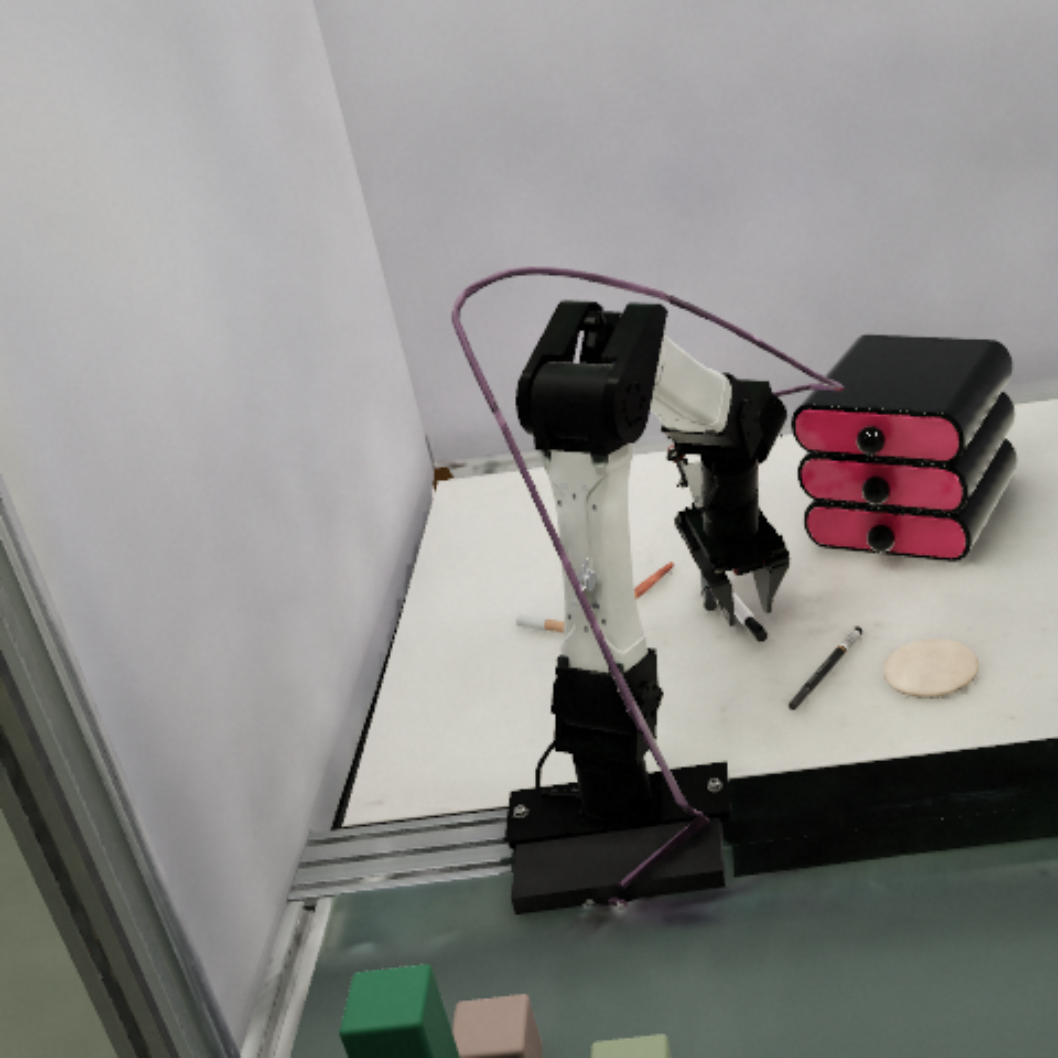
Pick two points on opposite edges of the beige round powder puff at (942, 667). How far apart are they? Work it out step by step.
Real size: about 9.2 cm
Opposite edges: (884, 667), (978, 667)
Apparent size = 978 - 884 = 94 px
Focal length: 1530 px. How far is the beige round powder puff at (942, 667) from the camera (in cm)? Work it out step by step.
Depth = focal length * real size / apparent size = 1530 * 9.2 / 94 = 149.7 cm
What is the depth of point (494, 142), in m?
1.88
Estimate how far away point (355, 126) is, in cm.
186.4
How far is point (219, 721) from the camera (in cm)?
126.1
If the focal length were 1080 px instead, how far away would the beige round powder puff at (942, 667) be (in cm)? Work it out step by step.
Depth = focal length * real size / apparent size = 1080 * 9.2 / 94 = 105.7 cm
